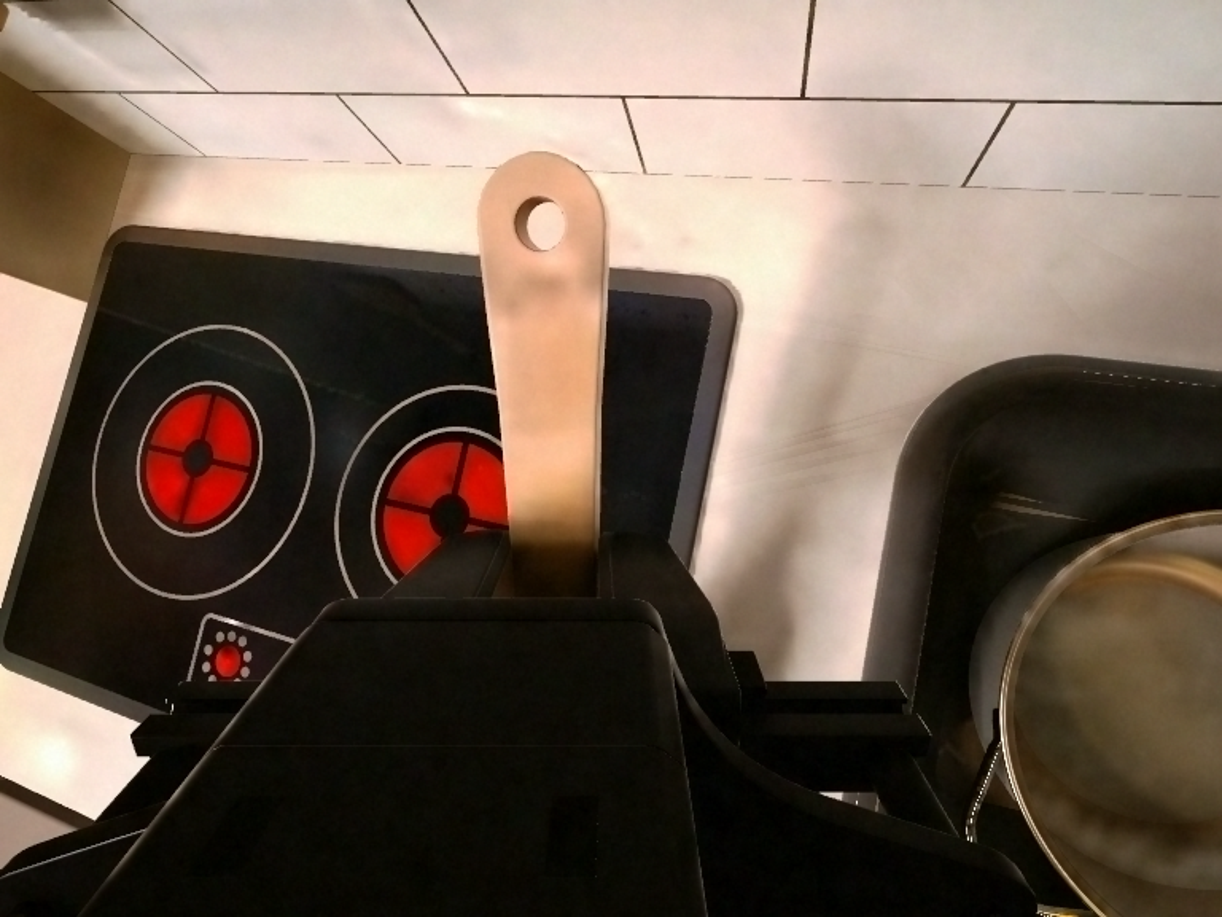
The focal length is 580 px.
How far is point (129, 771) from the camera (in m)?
0.219
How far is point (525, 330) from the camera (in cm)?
9.1
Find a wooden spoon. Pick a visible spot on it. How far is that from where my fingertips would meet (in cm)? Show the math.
Where the fingertips would meet: pixel (560, 572), depth ≈ 11.6 cm
Wooden spoon: pixel (564, 521), depth ≈ 10.1 cm
Ahead = object depth - fingertip depth = 10.1 - 11.6 = -1.5 cm
Right of the fingertips ≈ 0.2 cm
Down from the fingertips ≈ -1.2 cm
Distance = √(ahead² + right² + down²) = √((-1.5)² + 0.2² + (-1.2)²) = 1.9 cm
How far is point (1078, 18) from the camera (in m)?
0.116
